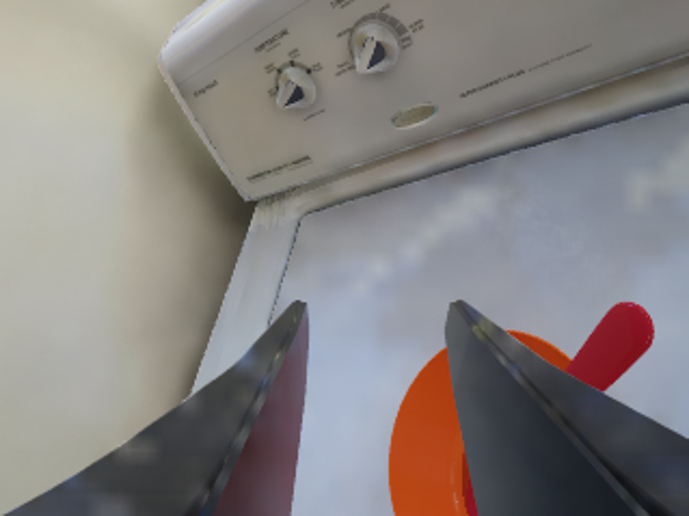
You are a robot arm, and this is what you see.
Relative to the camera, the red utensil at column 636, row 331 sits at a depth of 0.23 m.
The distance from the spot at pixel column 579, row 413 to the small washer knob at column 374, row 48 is 0.38 m.
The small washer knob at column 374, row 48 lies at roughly 0.40 m from the camera.
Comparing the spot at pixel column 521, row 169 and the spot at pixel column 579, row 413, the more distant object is the spot at pixel column 521, row 169.
